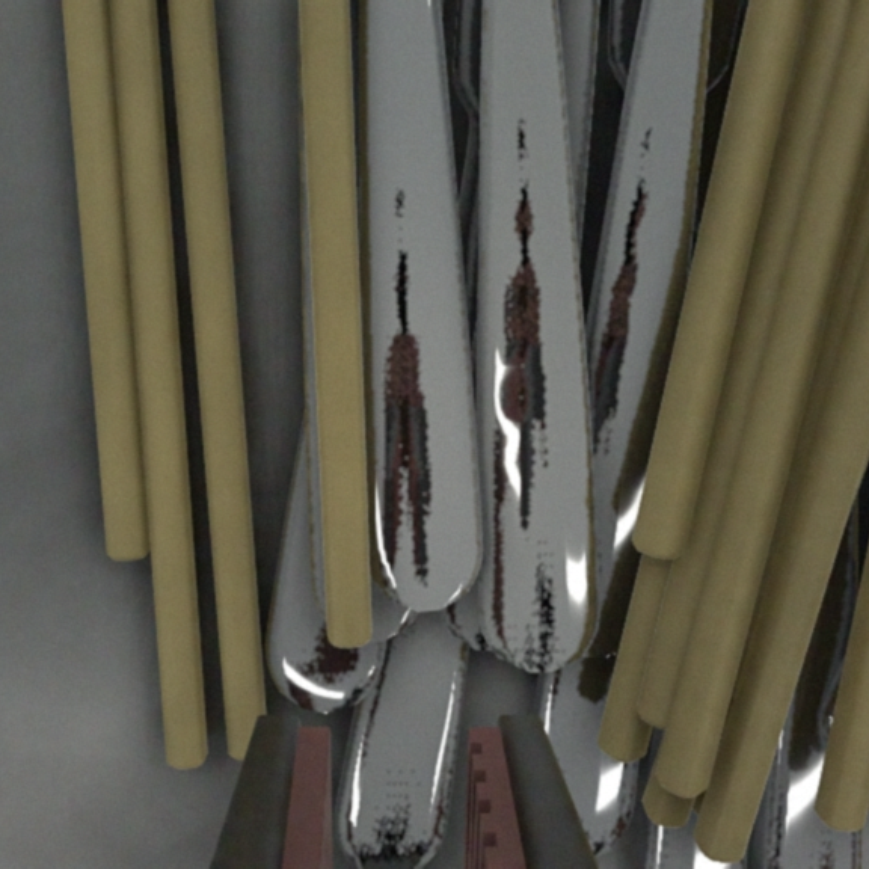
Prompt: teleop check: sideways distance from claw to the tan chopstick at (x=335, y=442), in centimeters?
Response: left 0.7 centimetres

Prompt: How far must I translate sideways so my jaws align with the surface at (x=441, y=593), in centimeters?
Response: right 0.7 centimetres

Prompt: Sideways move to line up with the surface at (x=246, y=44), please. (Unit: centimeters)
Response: left 2.0 centimetres

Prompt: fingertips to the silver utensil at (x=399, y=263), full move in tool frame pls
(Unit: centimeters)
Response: right 0.1 centimetres; up 4.7 centimetres; forward 4.6 centimetres

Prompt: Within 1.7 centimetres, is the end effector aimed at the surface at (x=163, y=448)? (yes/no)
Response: no

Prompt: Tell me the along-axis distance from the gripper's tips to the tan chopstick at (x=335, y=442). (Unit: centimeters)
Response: around 4.1 centimetres

